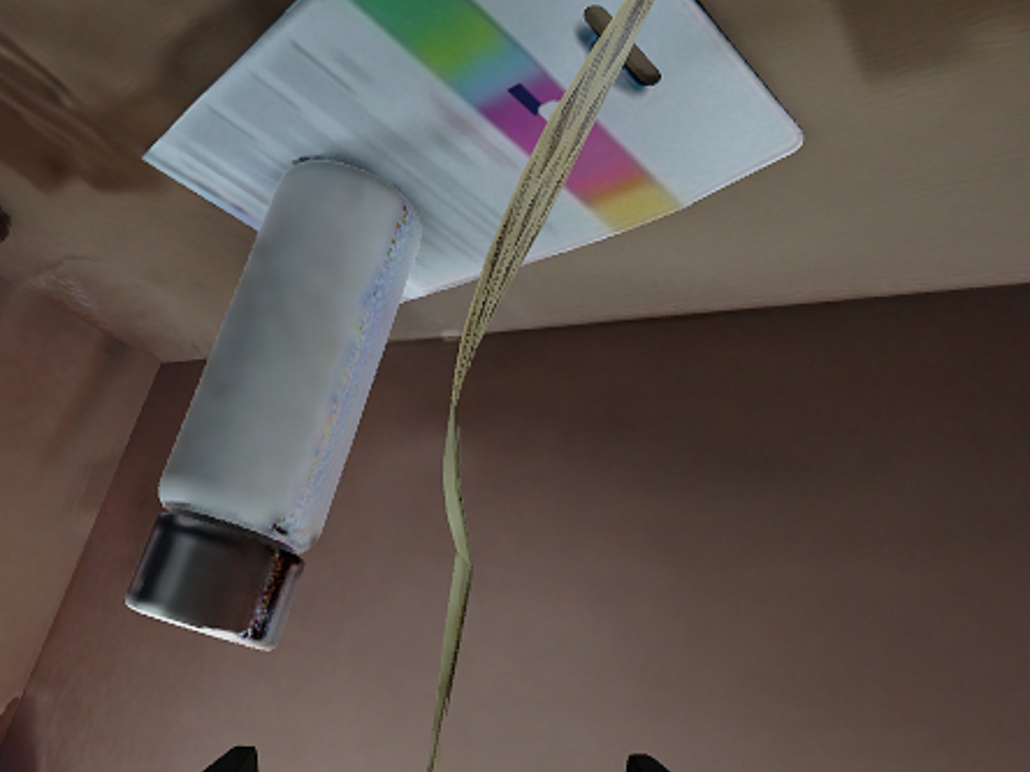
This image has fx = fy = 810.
Please tell me how long the bottle at pixel (249, 457) is. -> 150 millimeters
How wide does the bottle at pixel (249, 457) measure? -> 63 millimeters
How much distance separates the camera from the bottle at pixel (249, 457)? -> 289 millimeters
